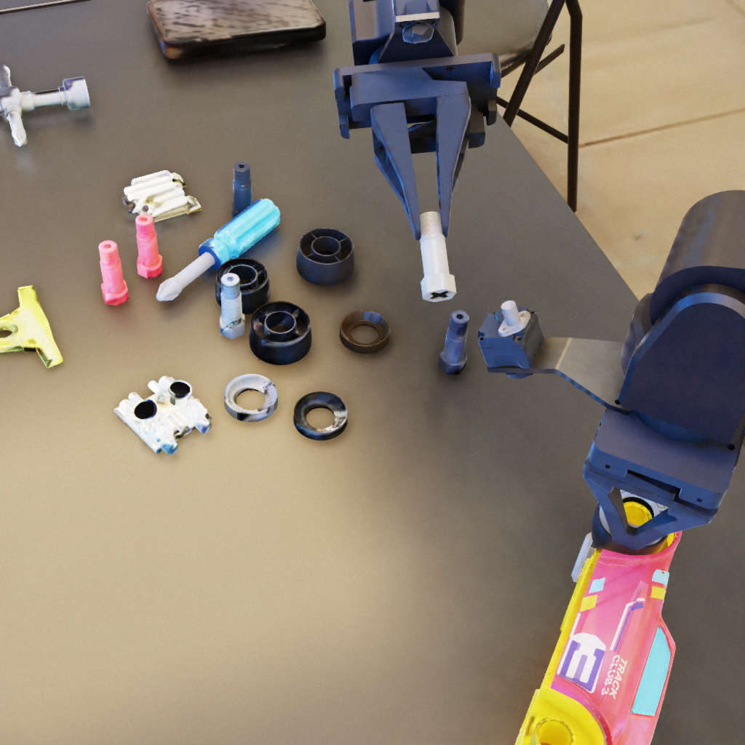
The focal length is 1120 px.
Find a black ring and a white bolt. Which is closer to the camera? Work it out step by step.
Black ring: pixel (303, 407), depth ≈ 80.7 cm
White bolt: pixel (430, 225), depth ≈ 68.1 cm
Compare the depths: 68.1 < 80.7
Answer: white bolt
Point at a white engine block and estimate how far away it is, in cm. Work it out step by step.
Position in the image: (187, 415)
Opposite edges: (136, 433), (193, 396)
Span in pixels = sqrt((193 - 136)^2 + (433 - 396)^2) = 68 px
Physical span ≈ 4.7 cm
Distance from the camera = focal length * physical span / span in pixels = 1120 * 4.7 / 68 = 77.4 cm
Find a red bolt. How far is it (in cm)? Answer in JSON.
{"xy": [109, 291], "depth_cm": 86.2}
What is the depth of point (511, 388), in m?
0.84
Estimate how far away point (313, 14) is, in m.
1.12
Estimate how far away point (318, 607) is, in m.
0.70
